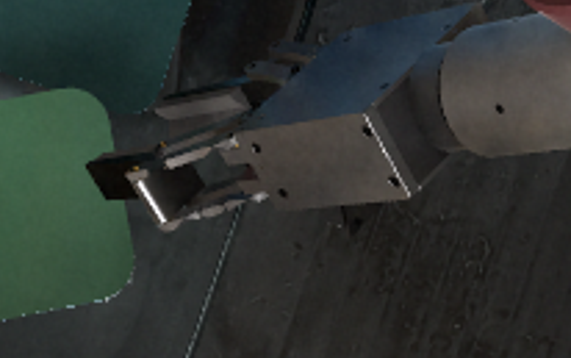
Judging by depth only, is the spot at <81, 126> nearer to the viewer than the spot at <289, 190>? Yes or no?

No

Tell me which of the spot at <295, 167> and the spot at <20, 67> sits nearer to the lens.

The spot at <295, 167>

How far is the spot at <212, 90> from where the picture was taken?

Approx. 31.0 inches

Nearer to camera: the spot at <478, 15>, or the spot at <20, 40>?

The spot at <478, 15>

